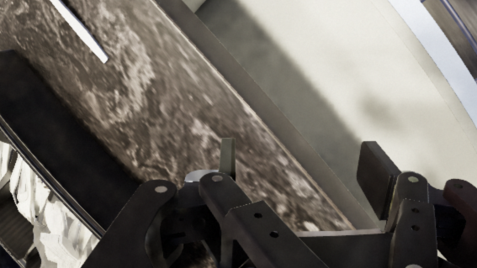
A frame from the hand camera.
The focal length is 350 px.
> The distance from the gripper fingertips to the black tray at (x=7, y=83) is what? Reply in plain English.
Straight-line range from the fingertips to the black tray at (x=7, y=83): 292 millimeters.
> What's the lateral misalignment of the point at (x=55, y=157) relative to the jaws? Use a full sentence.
With respect to the gripper tips, the lateral displacement of the point at (x=55, y=157) is 192 millimeters left.
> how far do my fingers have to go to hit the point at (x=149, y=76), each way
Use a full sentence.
For the tool tip to get to the point at (x=149, y=76), move it 100 millimeters left, 11 millimeters up and 121 millimeters forward.
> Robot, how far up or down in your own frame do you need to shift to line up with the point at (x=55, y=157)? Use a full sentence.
Measured in the wrist cam image, the point at (x=55, y=157)'s vertical distance from the end effector's aim line is 55 millimeters down.
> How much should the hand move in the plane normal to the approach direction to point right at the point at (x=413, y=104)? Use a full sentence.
It's 175 millimeters right and 38 millimeters down in the gripper's frame.
